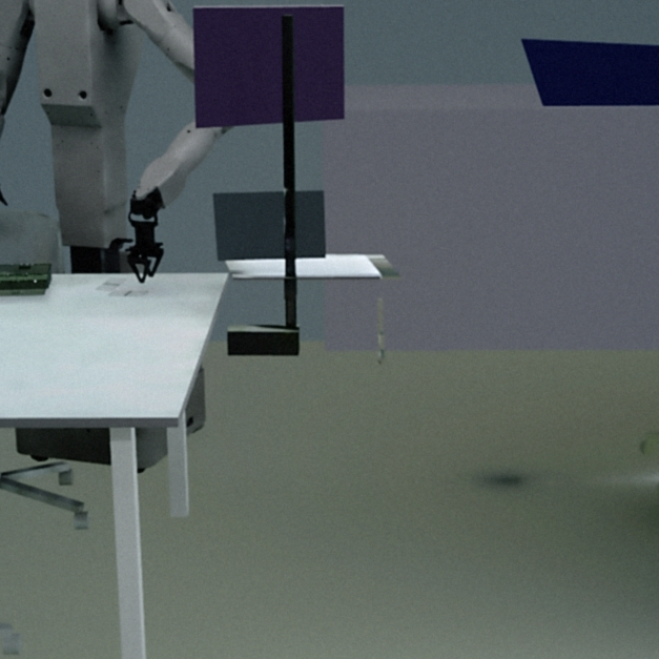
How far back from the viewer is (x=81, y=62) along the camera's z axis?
4759mm

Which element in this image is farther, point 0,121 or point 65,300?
point 0,121

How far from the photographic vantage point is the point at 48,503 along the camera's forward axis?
15.516 feet

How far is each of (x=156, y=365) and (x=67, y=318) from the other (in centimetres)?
49.4

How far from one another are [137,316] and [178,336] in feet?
0.742

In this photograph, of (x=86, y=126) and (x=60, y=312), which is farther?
(x=86, y=126)

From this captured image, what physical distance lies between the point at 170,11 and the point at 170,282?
0.852 meters

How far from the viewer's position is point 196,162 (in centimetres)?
454.6

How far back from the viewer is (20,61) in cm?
497.7

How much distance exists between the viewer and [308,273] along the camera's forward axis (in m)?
4.353

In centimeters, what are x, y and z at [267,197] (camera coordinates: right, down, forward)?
(-16.8, -35.9, 425.2)

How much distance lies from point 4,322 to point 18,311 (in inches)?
3.96

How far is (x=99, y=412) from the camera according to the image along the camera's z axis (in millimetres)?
3585

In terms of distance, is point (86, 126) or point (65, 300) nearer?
point (65, 300)

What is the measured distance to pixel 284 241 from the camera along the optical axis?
4325 mm

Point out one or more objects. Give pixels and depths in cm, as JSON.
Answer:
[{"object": "clear plastic box", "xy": [29, 276], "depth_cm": 454.6}]

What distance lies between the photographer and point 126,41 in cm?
496.6

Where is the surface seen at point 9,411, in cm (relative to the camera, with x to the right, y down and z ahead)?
(-72.9, 18.7, 359.8)
